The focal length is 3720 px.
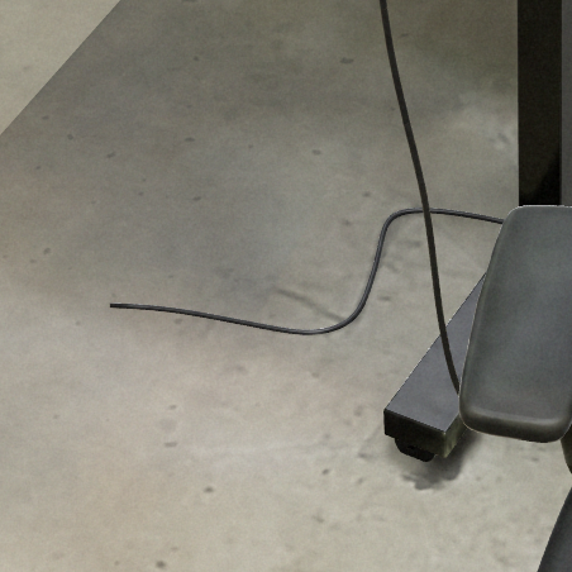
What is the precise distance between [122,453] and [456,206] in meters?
0.47

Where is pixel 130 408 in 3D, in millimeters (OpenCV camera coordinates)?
(-148, 117, 3559)

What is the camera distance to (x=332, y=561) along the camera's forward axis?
11.177ft

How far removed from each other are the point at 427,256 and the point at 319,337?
15.5 cm

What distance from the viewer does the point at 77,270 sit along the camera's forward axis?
3.70m

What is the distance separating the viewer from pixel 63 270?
370.2cm

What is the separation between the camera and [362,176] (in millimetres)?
3788

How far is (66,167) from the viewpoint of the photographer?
3813mm

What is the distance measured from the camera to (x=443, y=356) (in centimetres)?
350.4

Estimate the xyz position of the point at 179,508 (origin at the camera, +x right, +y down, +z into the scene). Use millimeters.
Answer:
(-99, 207, 3462)

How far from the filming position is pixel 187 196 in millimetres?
3775

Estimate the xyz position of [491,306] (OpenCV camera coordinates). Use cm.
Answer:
(15.7, 1.6, 283.0)

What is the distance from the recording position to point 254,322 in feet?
11.94

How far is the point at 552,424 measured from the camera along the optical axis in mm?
2754
